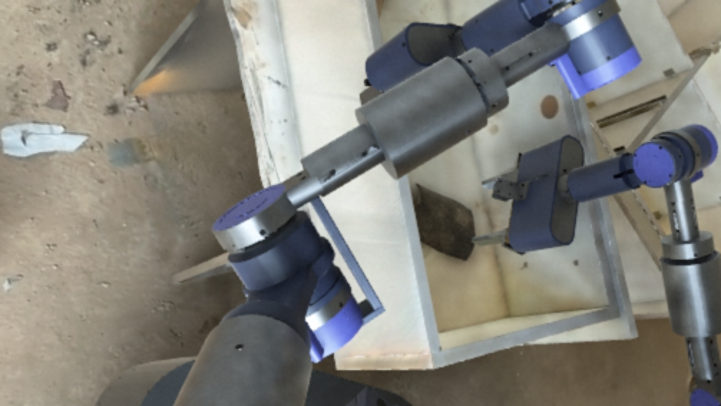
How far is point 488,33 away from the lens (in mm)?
684

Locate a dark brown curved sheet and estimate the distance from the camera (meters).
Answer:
(443, 231), 1.129 meters

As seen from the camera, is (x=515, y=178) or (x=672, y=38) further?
(x=672, y=38)

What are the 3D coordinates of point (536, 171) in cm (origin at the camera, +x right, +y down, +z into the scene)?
(25.0, -4.5, 97.4)

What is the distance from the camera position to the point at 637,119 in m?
1.837

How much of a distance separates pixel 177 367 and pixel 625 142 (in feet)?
4.071

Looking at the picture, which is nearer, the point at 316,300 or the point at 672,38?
the point at 316,300

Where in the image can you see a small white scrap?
(26, 145)

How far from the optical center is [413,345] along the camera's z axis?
2.785ft

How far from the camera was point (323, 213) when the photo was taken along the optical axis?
0.595 meters

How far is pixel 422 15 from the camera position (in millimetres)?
1227

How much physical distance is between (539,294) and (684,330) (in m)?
0.293

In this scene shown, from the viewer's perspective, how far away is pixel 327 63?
37.91 inches

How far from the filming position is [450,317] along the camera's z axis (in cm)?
112.2

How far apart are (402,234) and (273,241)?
295mm

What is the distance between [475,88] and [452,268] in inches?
23.68

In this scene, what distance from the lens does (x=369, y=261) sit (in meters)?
0.914

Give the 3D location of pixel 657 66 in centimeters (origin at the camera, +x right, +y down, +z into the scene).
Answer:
(86.8, -39.8, 199.8)

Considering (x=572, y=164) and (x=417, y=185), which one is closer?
(x=572, y=164)
